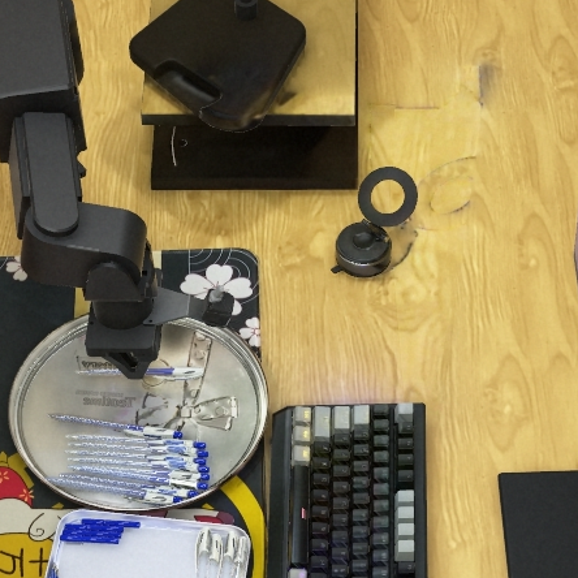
Is the pen near column 165, row 499 less than 1.3 metres away from where the picture was taken? No
what's the real distance the pen near column 165, row 499 to the desk lamp near column 192, row 48 0.49 metres
Report the depth value at the spot at column 228, row 492. 2.29 metres
What depth would a depth sensor at the camera report for the small black round stand near column 357, row 244? 2.46 metres
Could you estimate how far the spot at column 423, row 331 is from the camera? 2.42 metres
Distance of the desk lamp near column 192, row 48 from camera < 1.1 metres? No
The spot at column 405, row 451 is how far from the camera? 2.28 metres
